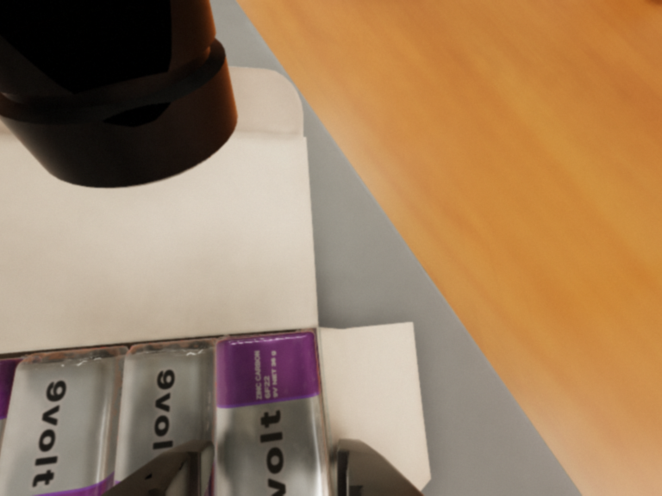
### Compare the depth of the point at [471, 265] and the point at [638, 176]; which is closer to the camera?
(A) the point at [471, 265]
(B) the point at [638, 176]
A

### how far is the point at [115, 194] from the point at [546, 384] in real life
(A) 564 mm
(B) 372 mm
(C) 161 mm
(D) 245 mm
C

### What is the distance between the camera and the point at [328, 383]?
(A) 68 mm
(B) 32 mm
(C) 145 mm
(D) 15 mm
A

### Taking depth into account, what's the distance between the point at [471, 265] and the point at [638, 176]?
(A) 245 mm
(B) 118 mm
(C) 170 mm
B

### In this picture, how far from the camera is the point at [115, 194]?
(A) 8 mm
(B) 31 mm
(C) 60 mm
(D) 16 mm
C

